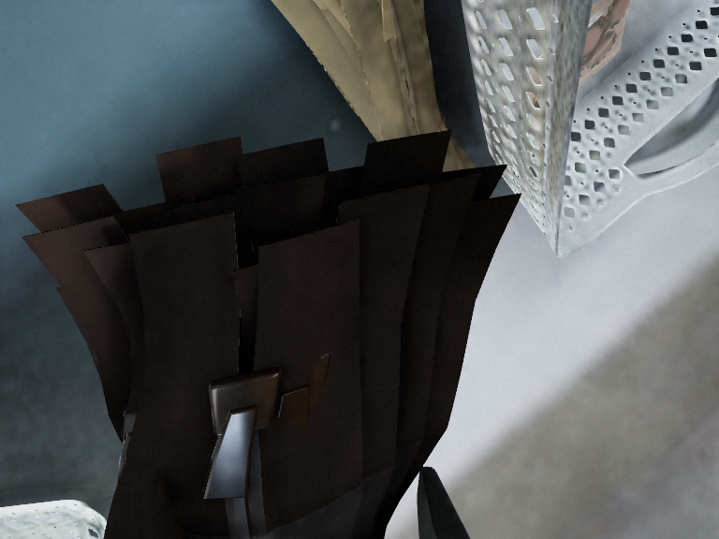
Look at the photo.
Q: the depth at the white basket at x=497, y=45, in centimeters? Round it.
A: Maybe 17 centimeters.
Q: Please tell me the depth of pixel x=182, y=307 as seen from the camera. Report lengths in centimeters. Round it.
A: 7 centimeters or so.
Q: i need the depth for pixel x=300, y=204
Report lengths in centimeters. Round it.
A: Around 8 centimeters.
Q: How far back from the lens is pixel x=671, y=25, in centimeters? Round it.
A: About 30 centimeters from the camera.
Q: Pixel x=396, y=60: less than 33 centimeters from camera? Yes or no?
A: Yes.
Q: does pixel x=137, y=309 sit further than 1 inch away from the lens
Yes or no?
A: Yes.
